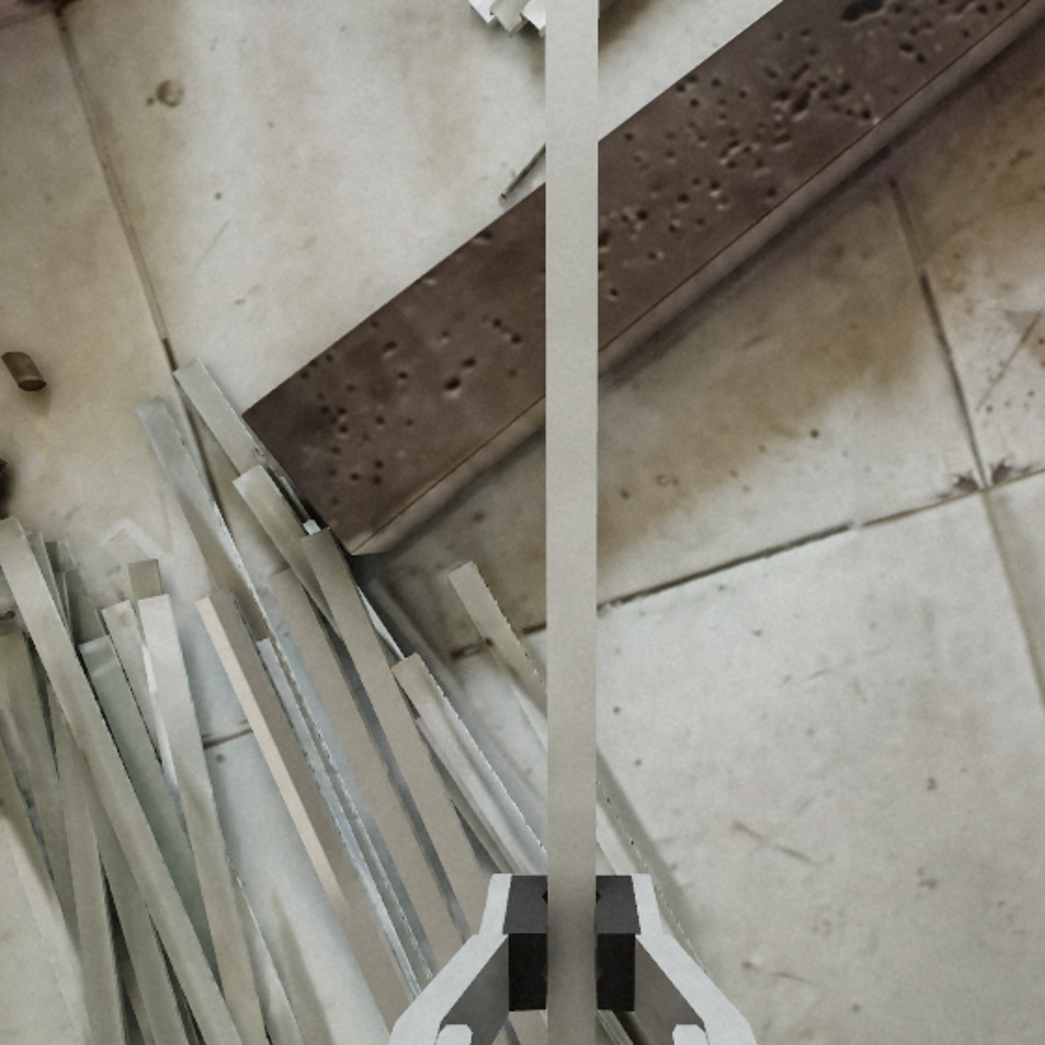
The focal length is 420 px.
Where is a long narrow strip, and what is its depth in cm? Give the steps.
Position in the image: (125, 740)
Edge pixels: (93, 641), (215, 951)
Span in the image = √((215 - 93)² + (951 - 641)²) = 333 px
True span ≈ 13.2 cm
Distance = focal length × true span / span in the image = 420 × 13.2 / 333 = 16.6 cm
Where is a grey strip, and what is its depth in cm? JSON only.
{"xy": [496, 636], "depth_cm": 17.2}
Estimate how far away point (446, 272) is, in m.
0.144
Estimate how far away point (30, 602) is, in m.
0.160
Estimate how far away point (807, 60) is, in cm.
14.4
